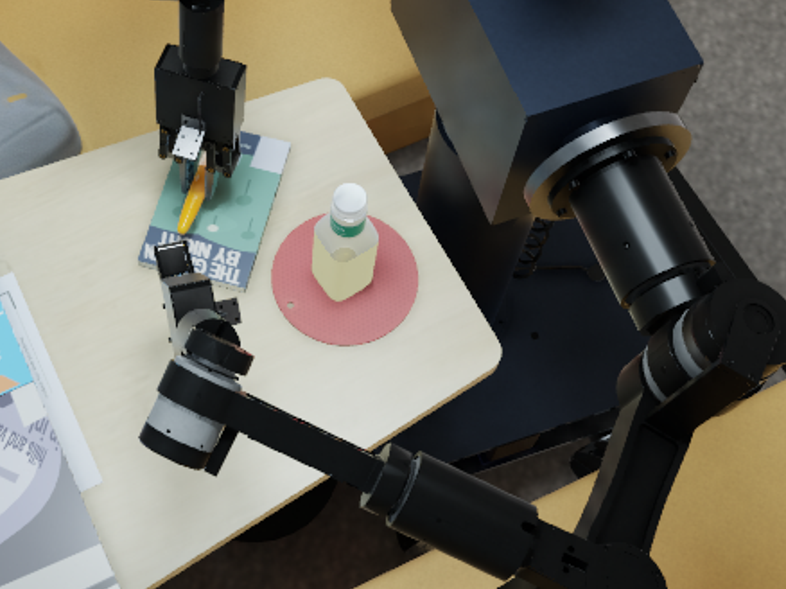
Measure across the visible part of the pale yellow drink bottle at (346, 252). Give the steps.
Real span ~ 7.6 cm
Edges: (312, 252), (376, 252)
Span in pixels = 376 - 312 = 64 px
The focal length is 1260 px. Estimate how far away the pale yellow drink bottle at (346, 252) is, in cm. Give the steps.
Distance from the camera = focal length * real span / span in pixels = 1260 * 7.6 / 64 = 149.6 cm
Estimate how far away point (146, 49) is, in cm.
202.1
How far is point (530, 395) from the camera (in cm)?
192.1
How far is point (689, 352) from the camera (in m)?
1.10
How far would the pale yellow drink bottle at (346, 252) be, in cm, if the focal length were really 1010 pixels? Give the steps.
Distance from the camera = focal length * real span / span in pixels = 1010 * 7.6 / 64 = 119.9 cm
